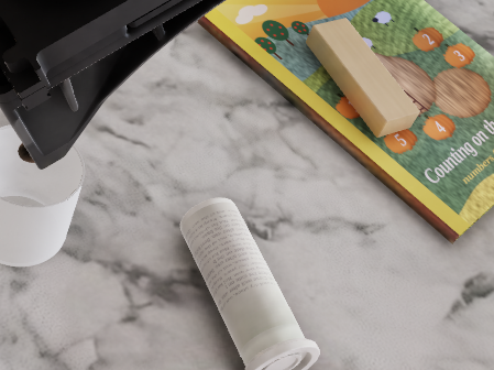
Judging by the image, how wide do you think the wooden block near (x=379, y=106) is in inches? Round it.
=> About 1 inch, judging by the image.
Quick one: is the white tube near (x=245, y=297) under 2 inches wide?
=> Yes.
how long the wooden block near (x=379, y=106) is in inches? Round it.
=> close to 3 inches
Tell me how far into the scene the wooden block near (x=379, y=106) sits, measured from the camera. Give it in inches. Round it.
=> I'd estimate 21 inches.
